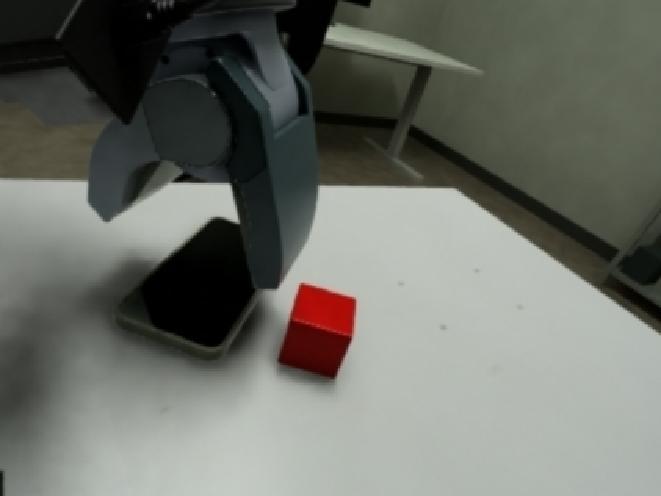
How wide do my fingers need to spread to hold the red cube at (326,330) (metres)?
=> 0.040
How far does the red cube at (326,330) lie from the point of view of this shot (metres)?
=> 0.258
